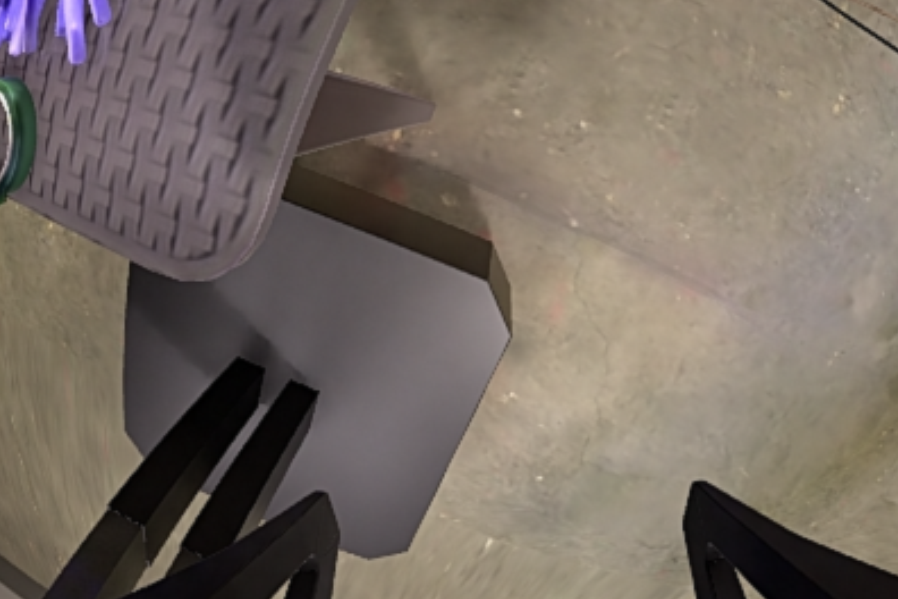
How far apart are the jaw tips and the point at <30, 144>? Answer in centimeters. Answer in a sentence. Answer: From the end effector fingertips to the point at <30, 144> it is 26.0 cm.
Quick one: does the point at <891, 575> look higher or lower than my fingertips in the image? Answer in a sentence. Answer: The point at <891, 575> is lower in the image.
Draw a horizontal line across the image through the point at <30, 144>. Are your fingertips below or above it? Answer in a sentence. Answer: In the image, the fingertips are below the point at <30, 144>.
